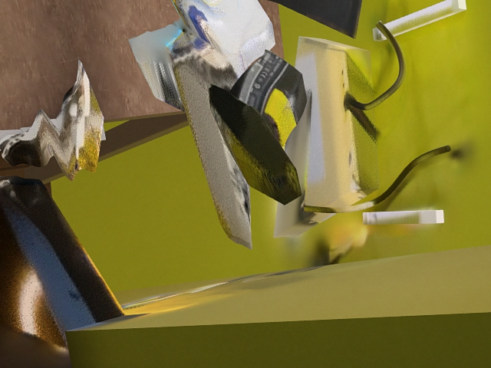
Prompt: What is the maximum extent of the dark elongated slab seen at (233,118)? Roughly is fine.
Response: 15cm.

